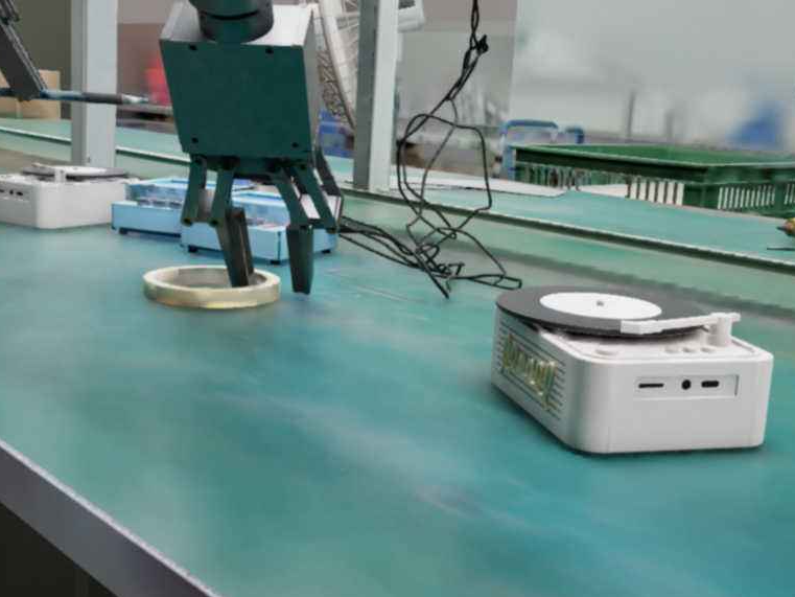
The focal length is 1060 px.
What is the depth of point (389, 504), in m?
0.394
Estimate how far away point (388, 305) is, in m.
0.743
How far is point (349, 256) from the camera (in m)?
0.939
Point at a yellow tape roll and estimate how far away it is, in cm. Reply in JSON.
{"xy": [161, 282], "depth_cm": 71.6}
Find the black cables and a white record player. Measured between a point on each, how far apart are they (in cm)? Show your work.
Black cables: at (349, 230), depth ≈ 89.5 cm
White record player: at (609, 392), depth ≈ 45.1 cm
Gap across the image ≈ 16.7 cm
Depth gap = 89.5 - 45.1 = 44.4 cm
Total distance = √(gap across the image² + depth gap²) = √(16.7² + 44.4²) = 47.4 cm
